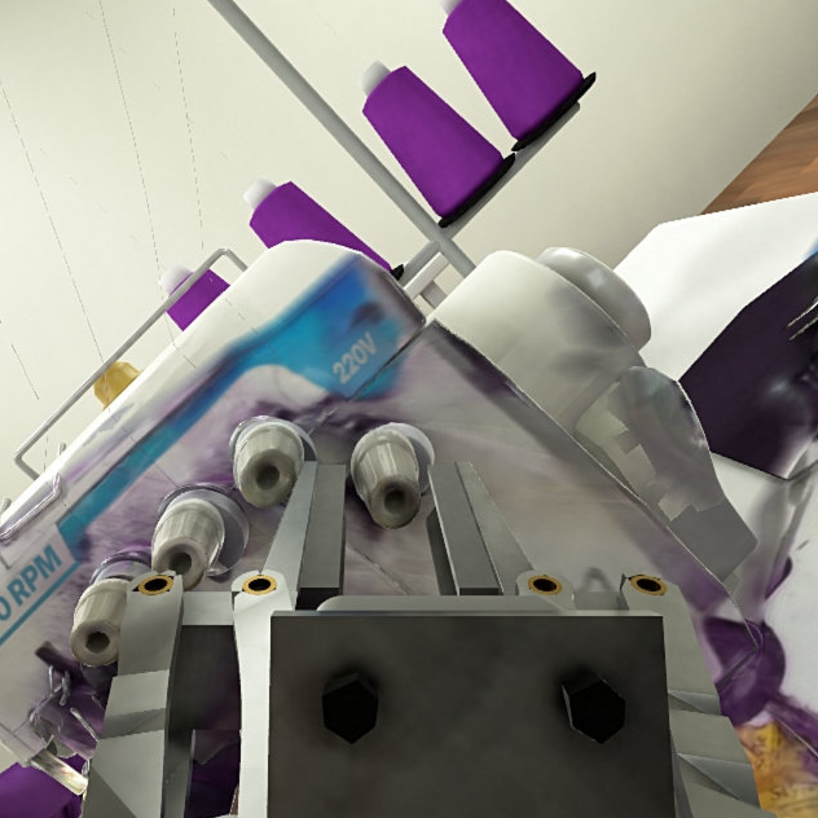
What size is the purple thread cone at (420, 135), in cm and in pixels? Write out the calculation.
Physical size ≈ 12.8 cm
Opposite edges: (361, 75), (477, 192)
Size in pixels = √((477 − 361)² + (192 − 75)²) = 165 px
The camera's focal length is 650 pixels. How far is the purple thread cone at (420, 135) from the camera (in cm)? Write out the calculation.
Distance from the camera = focal length × physical size ÷ size in pixels = 650 × 12.8 ÷ 165 = 50.4 cm
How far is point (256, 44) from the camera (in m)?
0.496
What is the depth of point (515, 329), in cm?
27.1
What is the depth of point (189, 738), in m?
0.117
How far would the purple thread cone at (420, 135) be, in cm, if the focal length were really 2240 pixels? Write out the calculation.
Distance from the camera = focal length × physical size ÷ size in pixels = 2240 × 12.8 ÷ 165 = 173.8 cm
